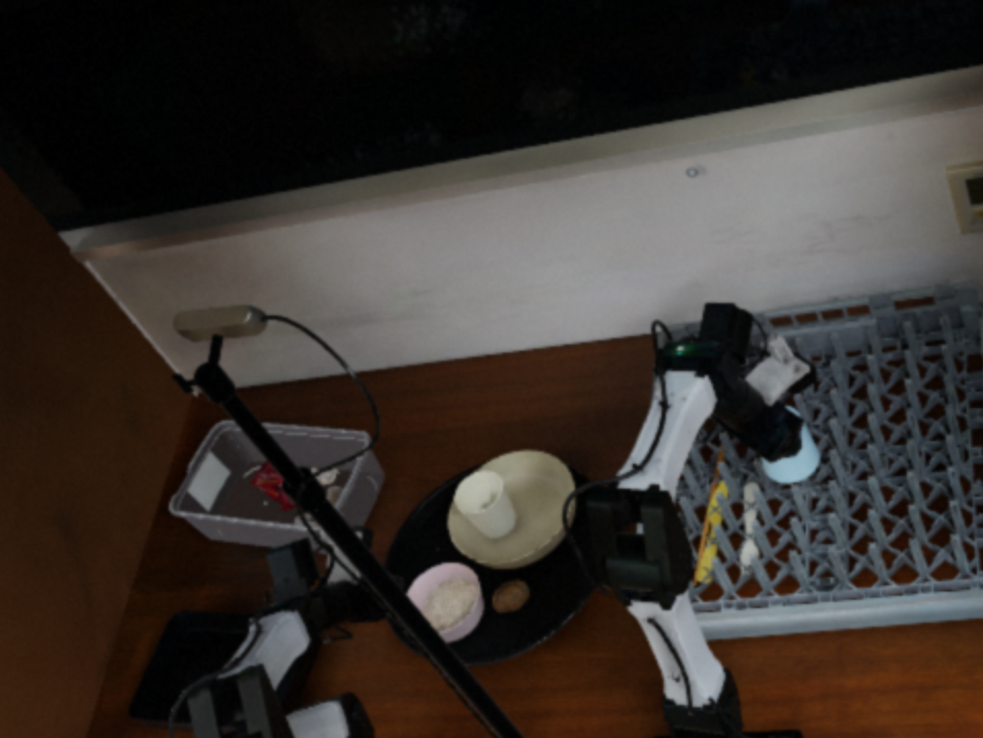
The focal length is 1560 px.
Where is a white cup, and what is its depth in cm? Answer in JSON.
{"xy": [489, 514], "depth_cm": 228.2}
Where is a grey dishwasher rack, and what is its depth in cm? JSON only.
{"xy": [827, 337], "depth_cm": 233.3}
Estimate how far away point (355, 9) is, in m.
2.147
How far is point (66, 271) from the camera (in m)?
2.526
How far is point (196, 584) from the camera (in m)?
2.501
